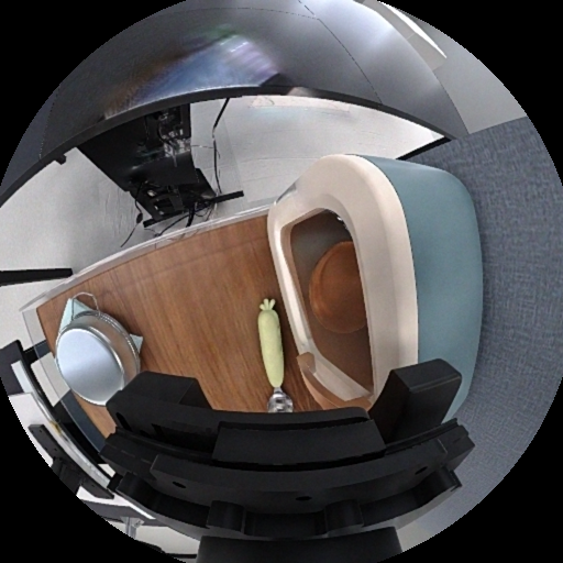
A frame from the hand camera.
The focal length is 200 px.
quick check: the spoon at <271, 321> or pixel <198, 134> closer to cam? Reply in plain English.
From the camera's viewpoint, the closer of the spoon at <271, 321> and pixel <198, 134> is the spoon at <271, 321>.
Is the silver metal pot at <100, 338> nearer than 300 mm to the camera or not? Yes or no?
Yes
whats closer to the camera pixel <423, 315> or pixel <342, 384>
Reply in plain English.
Between pixel <423, 315> and pixel <342, 384>, the one that comes first in depth is pixel <423, 315>.
